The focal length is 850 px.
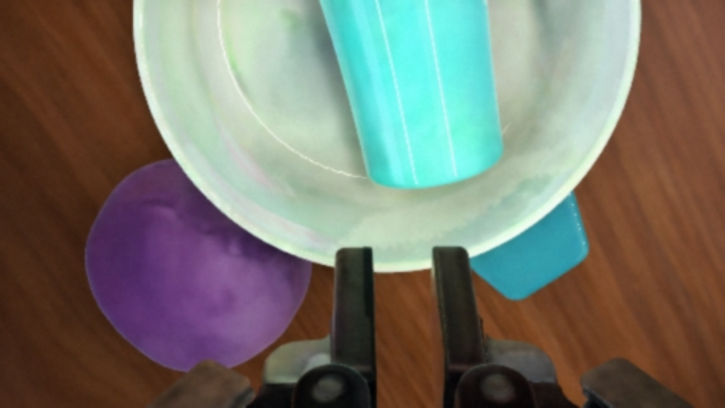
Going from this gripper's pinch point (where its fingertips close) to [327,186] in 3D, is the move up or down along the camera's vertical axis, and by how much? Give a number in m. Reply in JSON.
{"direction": "up", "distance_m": 0.022}

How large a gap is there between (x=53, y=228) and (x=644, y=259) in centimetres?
20.1

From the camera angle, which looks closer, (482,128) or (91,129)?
(482,128)

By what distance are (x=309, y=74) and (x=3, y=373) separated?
15.4 cm

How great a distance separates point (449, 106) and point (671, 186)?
0.322 ft

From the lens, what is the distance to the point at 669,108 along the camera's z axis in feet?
0.905

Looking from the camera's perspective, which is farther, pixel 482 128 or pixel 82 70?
pixel 82 70

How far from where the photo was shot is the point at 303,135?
0.899 ft

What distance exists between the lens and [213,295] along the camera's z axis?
0.230 meters

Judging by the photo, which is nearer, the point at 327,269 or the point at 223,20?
the point at 223,20

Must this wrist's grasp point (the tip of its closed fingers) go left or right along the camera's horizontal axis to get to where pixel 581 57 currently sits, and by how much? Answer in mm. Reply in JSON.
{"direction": "right", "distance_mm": 56}

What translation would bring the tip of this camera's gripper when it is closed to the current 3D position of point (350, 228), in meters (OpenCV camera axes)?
(-0.011, -0.009, 0.072)

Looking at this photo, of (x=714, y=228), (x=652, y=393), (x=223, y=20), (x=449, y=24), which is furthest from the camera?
(x=714, y=228)

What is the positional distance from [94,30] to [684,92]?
0.189 meters

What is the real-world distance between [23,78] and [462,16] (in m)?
0.144

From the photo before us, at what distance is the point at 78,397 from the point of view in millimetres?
305

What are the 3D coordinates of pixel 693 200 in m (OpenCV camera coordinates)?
(0.111, -0.001, 0.285)

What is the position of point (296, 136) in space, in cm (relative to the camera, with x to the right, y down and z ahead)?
(-2.1, -2.2, 27.4)

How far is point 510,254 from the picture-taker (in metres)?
0.229

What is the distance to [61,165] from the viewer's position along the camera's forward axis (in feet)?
0.920

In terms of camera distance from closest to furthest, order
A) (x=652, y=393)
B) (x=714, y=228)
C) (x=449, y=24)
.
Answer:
(x=652, y=393) → (x=449, y=24) → (x=714, y=228)

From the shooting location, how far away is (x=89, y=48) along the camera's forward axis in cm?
26.9

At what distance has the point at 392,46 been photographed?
0.222 meters

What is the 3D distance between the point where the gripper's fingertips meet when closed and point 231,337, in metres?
0.074

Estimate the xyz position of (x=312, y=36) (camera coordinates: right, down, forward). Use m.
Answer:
(-0.016, -0.052, 0.265)

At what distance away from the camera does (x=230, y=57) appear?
26.7 centimetres

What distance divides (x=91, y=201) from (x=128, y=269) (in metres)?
0.055
